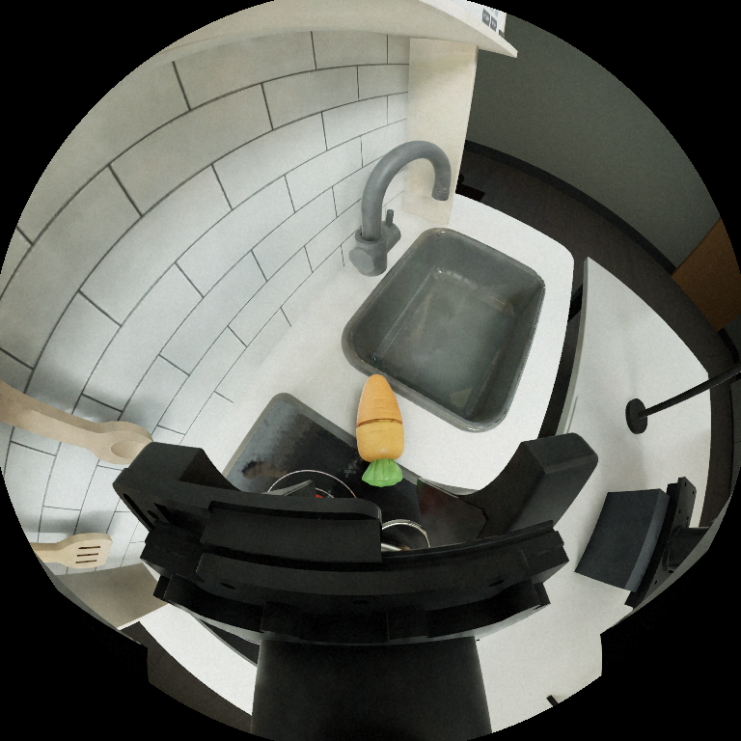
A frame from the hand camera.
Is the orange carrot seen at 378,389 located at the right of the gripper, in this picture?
Yes.
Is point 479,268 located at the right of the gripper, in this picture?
Yes.
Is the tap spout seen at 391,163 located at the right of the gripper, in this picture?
Yes.
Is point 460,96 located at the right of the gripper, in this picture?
Yes.
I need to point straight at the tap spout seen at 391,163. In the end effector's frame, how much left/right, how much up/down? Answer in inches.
Go 1.0 inches right and 8.4 inches up.
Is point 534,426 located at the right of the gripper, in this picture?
Yes.
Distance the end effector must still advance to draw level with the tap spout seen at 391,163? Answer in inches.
Roughly 5.2 inches ahead of the tips.
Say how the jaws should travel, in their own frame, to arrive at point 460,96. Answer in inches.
Using the gripper's own axes, the move from the fingertips to point 460,96 is 3.9 inches right, 12.4 inches up and 6.0 inches forward.
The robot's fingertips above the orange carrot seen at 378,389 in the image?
No.
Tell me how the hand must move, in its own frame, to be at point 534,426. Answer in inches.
You'd move 6.4 inches right, 0.5 inches down and 2.4 inches forward.
